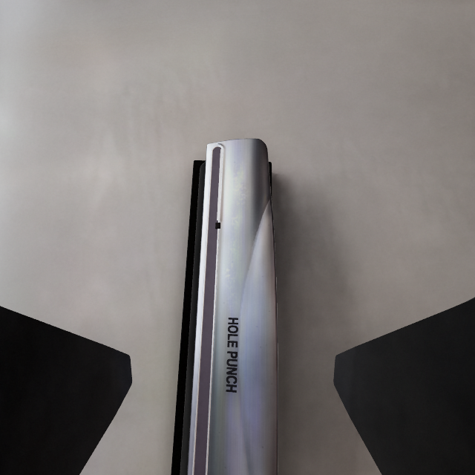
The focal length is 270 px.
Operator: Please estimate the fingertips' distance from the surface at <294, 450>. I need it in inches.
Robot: 4.4 in
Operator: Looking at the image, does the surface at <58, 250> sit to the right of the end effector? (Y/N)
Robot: N
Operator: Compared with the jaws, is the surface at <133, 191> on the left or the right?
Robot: left
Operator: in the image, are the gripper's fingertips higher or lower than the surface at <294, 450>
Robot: higher
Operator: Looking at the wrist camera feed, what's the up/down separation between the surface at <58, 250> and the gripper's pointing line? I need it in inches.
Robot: up by 0.7 in
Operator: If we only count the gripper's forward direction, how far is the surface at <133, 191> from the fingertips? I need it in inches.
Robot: 4.8 in
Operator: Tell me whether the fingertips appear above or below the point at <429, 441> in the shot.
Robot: above
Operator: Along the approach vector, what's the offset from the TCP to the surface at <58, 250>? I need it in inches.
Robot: 4.0 in
